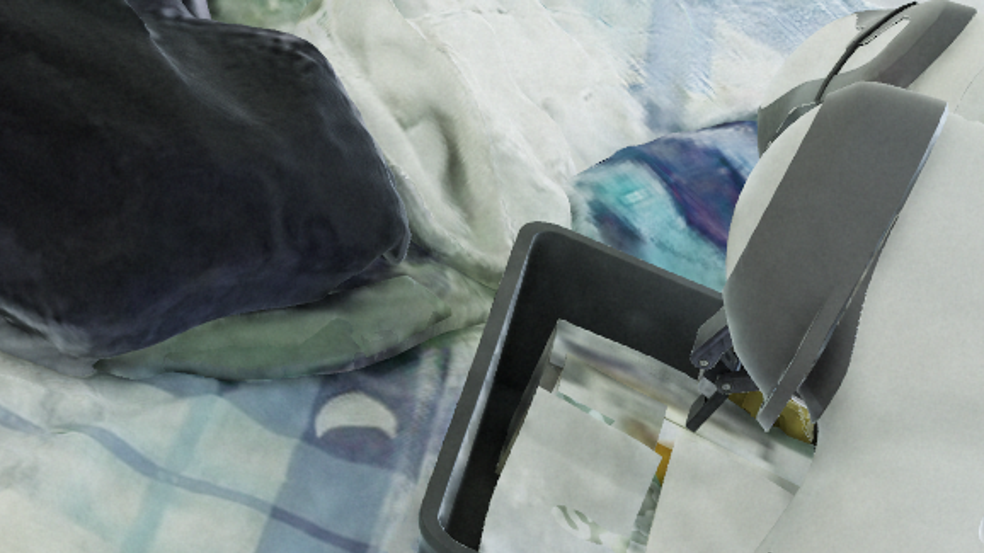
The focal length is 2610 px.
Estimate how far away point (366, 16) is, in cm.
177.4
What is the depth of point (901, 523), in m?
0.785
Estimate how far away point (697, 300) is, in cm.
164.4
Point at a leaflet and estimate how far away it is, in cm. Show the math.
Pixel: (617, 399)
Edges: (560, 374), (661, 428)
Apparent size = sqrt((661 - 560)^2 + (428 - 374)^2) = 115 px
True size: about 6.7 cm
Distance = focal length * true size / apparent size = 2610 * 6.7 / 115 = 152.1 cm
